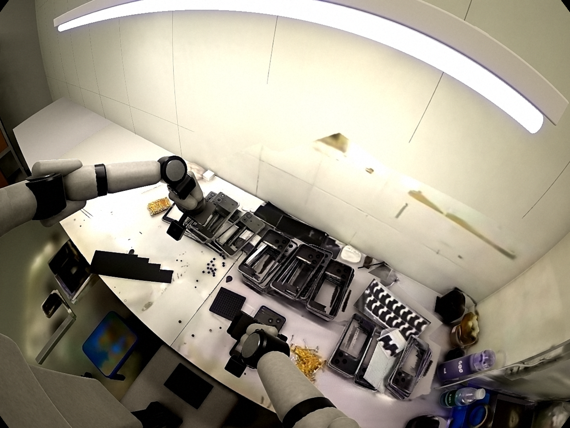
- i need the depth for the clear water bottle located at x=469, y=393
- That's 40.5 cm.
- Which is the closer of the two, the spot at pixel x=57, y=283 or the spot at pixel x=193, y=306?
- The spot at pixel x=193, y=306 is the nearer one.
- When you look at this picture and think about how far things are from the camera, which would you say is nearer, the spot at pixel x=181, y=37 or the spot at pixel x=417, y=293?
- the spot at pixel x=181, y=37
